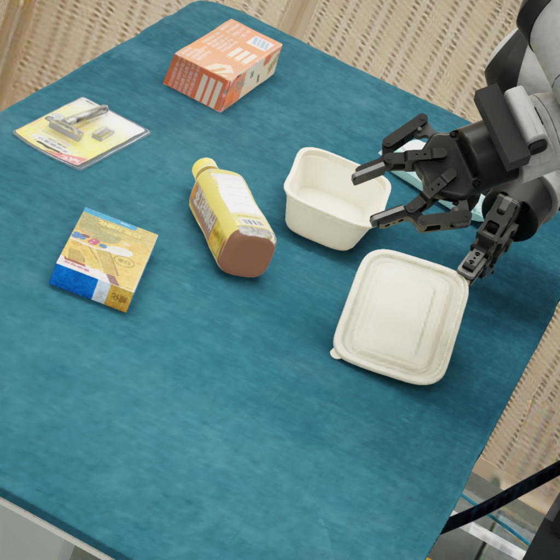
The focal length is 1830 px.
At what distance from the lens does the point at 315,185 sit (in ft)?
7.841

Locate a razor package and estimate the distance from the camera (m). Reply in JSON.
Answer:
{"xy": [66, 136], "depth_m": 2.247}

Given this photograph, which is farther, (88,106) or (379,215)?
(88,106)

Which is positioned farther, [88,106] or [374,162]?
[88,106]

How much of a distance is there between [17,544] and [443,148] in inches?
24.63

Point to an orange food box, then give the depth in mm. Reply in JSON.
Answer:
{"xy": [193, 74], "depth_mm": 2508}

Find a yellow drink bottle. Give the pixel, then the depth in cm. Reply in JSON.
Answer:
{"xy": [239, 238], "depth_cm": 207.6}

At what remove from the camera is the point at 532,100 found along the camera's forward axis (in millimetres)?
2005

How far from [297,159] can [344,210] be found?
97 mm

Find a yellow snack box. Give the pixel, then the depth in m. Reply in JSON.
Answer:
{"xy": [118, 250], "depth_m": 2.003}

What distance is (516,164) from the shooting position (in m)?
1.950

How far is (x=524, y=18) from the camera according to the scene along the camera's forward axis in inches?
77.22

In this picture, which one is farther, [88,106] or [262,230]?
[88,106]

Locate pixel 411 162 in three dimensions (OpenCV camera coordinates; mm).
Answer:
(144, -129, 2010)

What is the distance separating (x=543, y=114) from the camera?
1.990m

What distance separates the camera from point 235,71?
2.530 meters

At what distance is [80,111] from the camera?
7.680 ft

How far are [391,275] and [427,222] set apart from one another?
0.487ft

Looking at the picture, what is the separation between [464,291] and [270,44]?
697 mm

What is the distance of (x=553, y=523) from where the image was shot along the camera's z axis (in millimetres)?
1876

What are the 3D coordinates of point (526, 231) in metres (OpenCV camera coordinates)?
(0.298, -0.059, 2.216)
